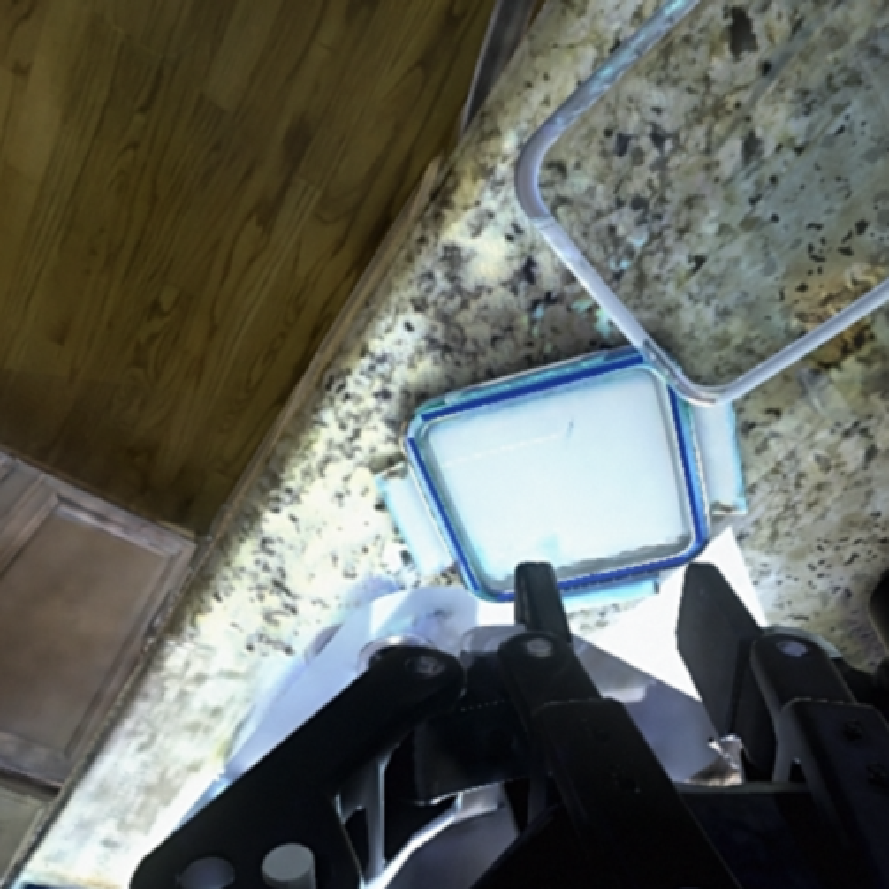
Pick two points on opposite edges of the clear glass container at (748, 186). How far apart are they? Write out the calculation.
True size ≈ 16.3 cm
Opposite edges: (660, 7), (869, 312)
Apparent size = √((869 - 660)² + (312 - 7)²) = 370 px
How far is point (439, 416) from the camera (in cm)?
45.4
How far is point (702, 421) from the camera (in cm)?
45.4
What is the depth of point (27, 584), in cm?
131.1
